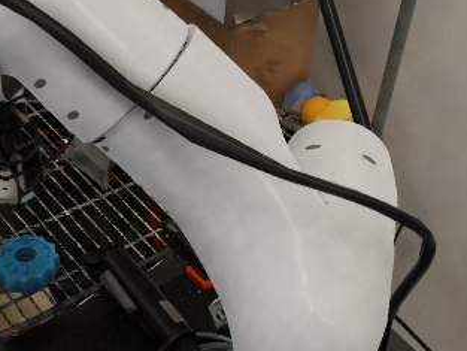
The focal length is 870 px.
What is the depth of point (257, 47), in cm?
140.1
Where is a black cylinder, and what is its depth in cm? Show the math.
Position in the image: (142, 306)
Edge pixels: (140, 323), (168, 300)
Size in the image = √((168 - 140)² + (323 - 300)²) = 36 px
True size ≈ 4.1 cm
Distance from the camera = focal length · true size / size in the image = 870 · 4.1 / 36 = 99.1 cm
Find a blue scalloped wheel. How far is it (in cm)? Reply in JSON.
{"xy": [15, 268], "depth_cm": 111.7}
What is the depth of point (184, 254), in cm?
114.1
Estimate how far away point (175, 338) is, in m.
0.99
